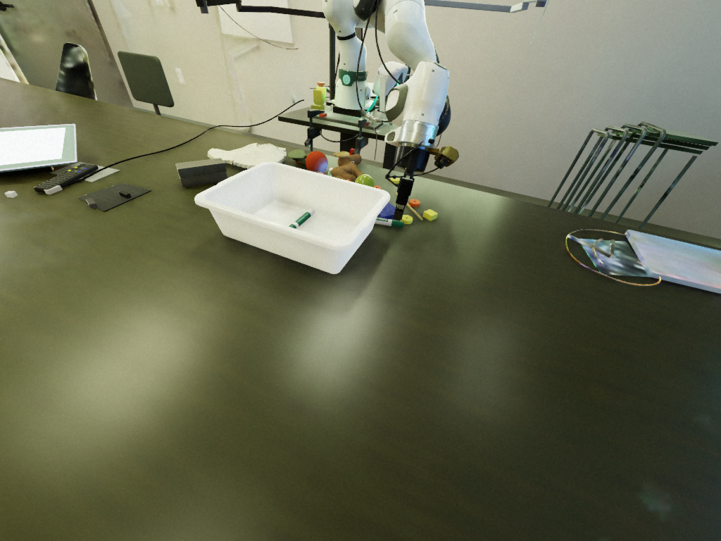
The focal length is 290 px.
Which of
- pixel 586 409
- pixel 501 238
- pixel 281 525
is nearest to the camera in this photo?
pixel 281 525

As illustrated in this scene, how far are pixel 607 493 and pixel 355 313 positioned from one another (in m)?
0.408

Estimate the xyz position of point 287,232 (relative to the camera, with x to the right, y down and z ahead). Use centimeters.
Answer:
(-13.7, -7.2, 53.8)

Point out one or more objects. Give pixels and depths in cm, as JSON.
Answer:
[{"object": "tablet", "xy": [47, 139], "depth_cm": 86.3}, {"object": "white plastic bin", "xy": [267, 189], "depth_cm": 79.0}]

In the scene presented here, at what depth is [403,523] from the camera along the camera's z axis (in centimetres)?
31.3

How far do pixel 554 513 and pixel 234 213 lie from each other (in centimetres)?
66.2

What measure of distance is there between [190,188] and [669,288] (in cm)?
126.6

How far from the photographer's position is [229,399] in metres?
0.398

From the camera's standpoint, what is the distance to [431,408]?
409 millimetres

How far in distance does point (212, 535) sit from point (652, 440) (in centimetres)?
57.1

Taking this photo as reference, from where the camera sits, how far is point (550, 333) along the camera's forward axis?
1.744ft

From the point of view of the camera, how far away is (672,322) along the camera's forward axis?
22.77 inches

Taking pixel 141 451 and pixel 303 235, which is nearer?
pixel 141 451

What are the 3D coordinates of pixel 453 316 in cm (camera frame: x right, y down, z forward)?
(17.6, 8.8, 54.5)

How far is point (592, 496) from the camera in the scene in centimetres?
34.4

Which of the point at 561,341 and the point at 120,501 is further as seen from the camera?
the point at 561,341

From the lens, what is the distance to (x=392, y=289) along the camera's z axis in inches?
23.19

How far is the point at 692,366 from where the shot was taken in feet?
1.639
